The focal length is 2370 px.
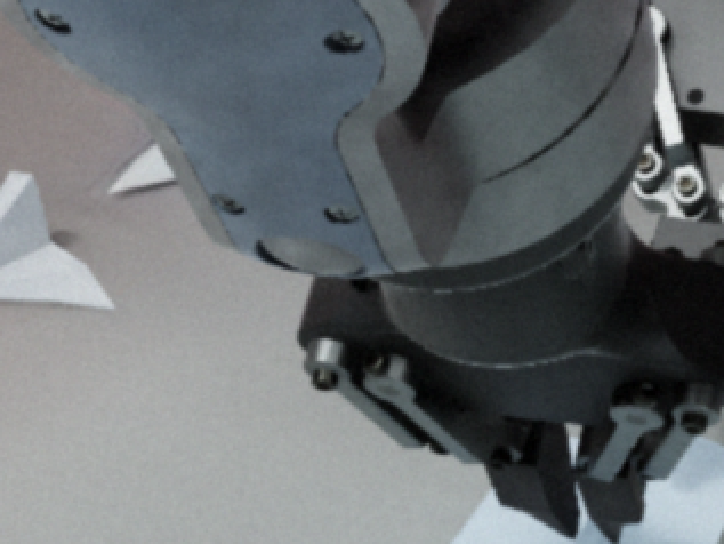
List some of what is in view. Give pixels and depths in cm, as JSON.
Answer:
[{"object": "white folded paper", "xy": [1, 261], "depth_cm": 74.9}]

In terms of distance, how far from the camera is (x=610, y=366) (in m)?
0.47

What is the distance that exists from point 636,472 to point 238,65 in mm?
233

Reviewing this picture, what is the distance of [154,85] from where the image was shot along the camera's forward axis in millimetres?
310

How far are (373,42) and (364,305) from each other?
0.617ft

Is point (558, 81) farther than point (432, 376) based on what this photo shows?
No

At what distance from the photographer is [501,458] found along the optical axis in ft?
1.71

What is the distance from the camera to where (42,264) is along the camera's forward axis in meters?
0.75

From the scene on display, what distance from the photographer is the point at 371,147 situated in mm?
319

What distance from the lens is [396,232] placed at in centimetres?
33.8

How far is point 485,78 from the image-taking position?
34.7 centimetres

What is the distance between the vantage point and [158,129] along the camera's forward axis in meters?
0.33

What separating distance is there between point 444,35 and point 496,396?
15.6 cm

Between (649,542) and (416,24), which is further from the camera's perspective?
(649,542)

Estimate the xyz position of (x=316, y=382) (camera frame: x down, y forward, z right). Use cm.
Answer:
(2.3, 48.7, -0.9)

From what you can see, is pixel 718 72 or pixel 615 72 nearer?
pixel 615 72

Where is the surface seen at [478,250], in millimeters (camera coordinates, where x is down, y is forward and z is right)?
(-4, 389, 19)
